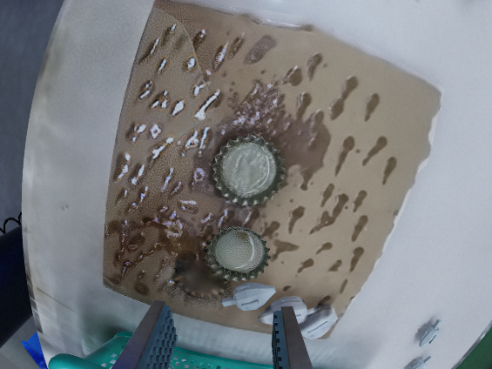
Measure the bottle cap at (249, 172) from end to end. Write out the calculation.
True span ≈ 3.0 cm
Opposite edges: (246, 137), (252, 207)
Apparent span = √((252 - 246)² + (207 - 137)²) = 70 px
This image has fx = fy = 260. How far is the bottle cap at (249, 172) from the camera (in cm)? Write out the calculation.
Depth = focal length · true span / apparent span = 260 · 3.0 / 70 = 11.1 cm
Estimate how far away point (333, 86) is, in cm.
11.1
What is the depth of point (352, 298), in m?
0.127
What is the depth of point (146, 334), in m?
0.070
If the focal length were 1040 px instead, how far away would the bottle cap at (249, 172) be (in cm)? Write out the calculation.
Depth = focal length · true span / apparent span = 1040 · 3.0 / 70 = 44.6 cm
